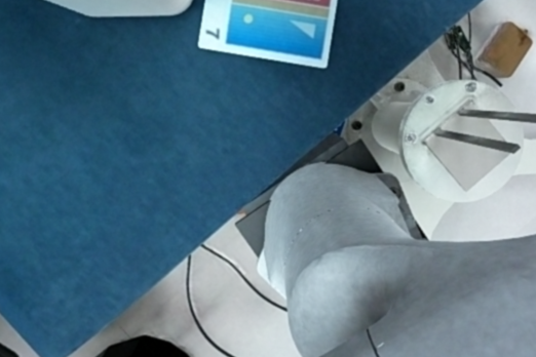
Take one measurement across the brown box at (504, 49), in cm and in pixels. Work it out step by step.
Physical size ~ 10.4 cm
Edges: (487, 38), (521, 60)
Size in the image = sqrt((521 - 487)**2 + (60 - 38)**2) = 40 px
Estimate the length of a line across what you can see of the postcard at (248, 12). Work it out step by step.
Physical size ~ 14.2 cm
Edges: (204, 5), (332, 26)
Size in the image = sqrt((332 - 204)**2 + (26 - 5)**2) = 130 px
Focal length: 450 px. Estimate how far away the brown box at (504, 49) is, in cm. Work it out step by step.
Depth = focal length * physical size / size in the image = 450 * 10.4 / 40 = 117.0 cm
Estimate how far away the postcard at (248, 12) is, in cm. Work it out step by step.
Depth = focal length * physical size / size in the image = 450 * 14.2 / 130 = 49.2 cm
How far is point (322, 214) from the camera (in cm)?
36.1
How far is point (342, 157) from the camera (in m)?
0.499
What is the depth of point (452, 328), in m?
0.161
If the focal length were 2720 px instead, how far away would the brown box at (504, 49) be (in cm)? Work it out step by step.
Depth = focal length * physical size / size in the image = 2720 * 10.4 / 40 = 707.2 cm
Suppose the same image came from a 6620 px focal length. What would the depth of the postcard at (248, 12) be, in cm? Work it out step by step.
Depth = focal length * physical size / size in the image = 6620 * 14.2 / 130 = 723.1 cm
